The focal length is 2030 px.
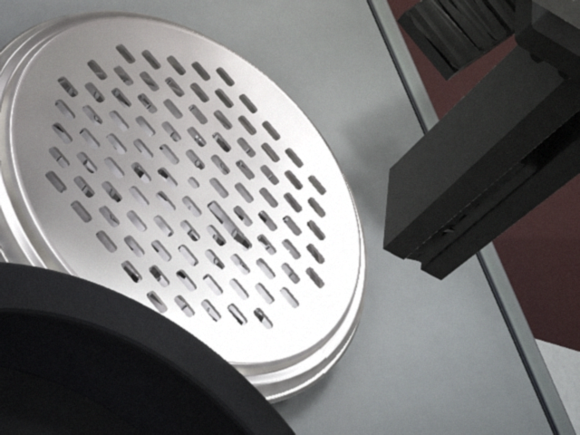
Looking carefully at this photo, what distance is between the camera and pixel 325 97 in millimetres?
771

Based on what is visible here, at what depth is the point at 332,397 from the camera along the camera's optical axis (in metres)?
0.685

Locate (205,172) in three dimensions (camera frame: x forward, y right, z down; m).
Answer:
(0.670, -0.028, -0.015)

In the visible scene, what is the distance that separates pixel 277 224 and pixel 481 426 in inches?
4.36

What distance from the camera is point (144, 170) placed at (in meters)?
0.656

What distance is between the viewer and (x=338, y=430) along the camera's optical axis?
0.678m

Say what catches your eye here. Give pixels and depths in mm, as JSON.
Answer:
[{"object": "round slotted metal plate", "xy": [24, 188], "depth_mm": 624}]

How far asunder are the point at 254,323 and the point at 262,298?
0.011m

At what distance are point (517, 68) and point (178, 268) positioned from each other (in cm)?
18.4

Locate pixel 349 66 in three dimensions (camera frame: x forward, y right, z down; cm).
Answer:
(79.0, 2.3, -5.9)

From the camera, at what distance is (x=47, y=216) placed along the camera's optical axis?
62.4cm

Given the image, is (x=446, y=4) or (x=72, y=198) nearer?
(x=72, y=198)

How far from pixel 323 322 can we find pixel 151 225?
0.066 m

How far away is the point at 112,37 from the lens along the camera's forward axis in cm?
68.0

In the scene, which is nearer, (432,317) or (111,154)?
(111,154)

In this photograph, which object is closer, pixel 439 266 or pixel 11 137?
pixel 439 266

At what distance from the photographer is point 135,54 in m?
0.682

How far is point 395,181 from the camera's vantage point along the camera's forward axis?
20.64 inches
